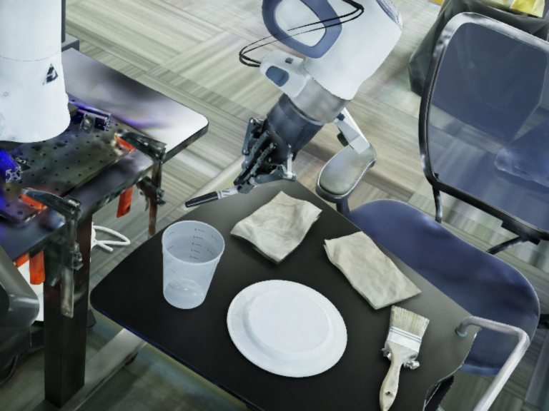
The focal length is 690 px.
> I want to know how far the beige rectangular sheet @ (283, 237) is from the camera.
~1.23 m
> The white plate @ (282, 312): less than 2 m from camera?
yes
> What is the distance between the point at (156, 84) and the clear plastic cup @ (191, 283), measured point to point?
~1.97 m
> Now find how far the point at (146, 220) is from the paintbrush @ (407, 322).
~1.27 m
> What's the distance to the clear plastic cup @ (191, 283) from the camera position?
~1.02 m
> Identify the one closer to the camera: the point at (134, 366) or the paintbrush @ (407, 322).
the paintbrush @ (407, 322)
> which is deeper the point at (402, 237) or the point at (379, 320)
the point at (402, 237)
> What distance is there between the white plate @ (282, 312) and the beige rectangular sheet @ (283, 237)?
~0.19 m
